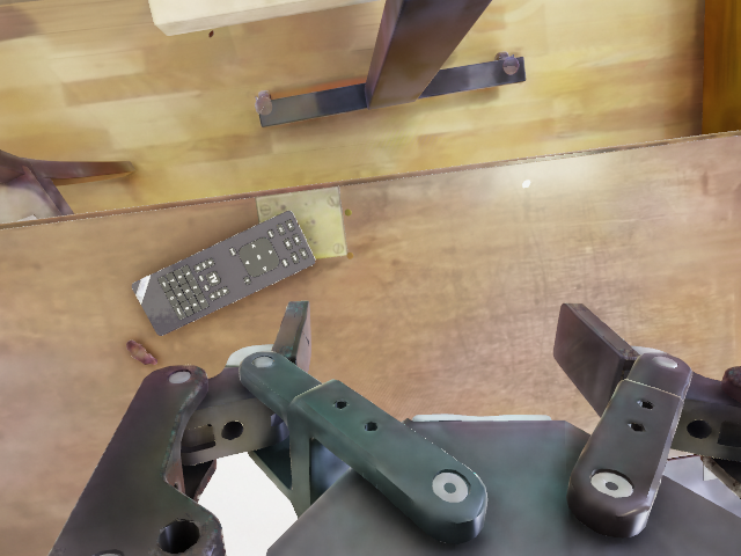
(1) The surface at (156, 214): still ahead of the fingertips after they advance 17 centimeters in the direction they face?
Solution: Yes.
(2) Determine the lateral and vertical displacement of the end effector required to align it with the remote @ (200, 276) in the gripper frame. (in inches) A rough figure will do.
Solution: The gripper should go 7 inches to the left and 3 inches down.
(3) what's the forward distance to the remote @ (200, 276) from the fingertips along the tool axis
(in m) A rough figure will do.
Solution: Close to 0.24 meters.
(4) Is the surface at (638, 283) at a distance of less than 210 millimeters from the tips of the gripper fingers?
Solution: No.
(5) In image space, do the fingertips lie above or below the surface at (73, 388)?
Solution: The fingertips appear above the surface at (73, 388) in the photo.
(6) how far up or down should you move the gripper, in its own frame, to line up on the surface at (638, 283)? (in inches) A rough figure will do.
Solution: The up/down offset of the surface at (638, 283) from the tool axis, in the end effector's frame, is 4 inches down.
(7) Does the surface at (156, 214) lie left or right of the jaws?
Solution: Left, as far as I can tell.
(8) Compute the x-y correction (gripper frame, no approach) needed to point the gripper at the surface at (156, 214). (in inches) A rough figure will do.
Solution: To center the surface at (156, 214) on the tool axis, the gripper moves 8 inches to the left and 1 inch down.
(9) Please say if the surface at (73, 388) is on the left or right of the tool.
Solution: Easy: left.
